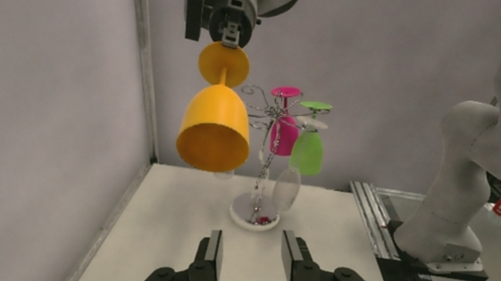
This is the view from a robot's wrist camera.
Question: Does point <230, 65> appear on the left or right relative to the tool tip?
Answer: Left

Question: How much up or down, in end-effector terms, separates the jaws' aim from the orange wine glass near <219, 145>?
Answer: Up by 2.3 cm

Question: Right or left: which way to slide the gripper toward the orange wine glass near <219, 145>?
Answer: Left

Question: gripper cam: up or down to line up with point <230, 65>?
Answer: Up

Question: What distance is point <244, 130> from the robot's fingertips?
Answer: 15.8 cm

